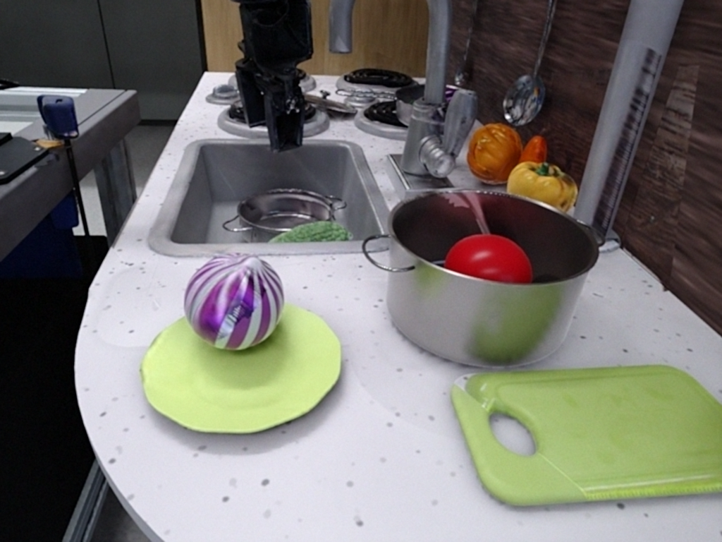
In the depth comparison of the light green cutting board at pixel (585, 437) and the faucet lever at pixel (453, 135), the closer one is the light green cutting board.
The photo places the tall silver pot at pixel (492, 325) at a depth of 26 centimeters.
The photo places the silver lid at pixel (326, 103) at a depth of 65 centimeters.
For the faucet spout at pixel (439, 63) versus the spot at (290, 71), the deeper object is the faucet spout at pixel (439, 63).
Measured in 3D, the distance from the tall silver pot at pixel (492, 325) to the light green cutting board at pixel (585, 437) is 6 centimeters.
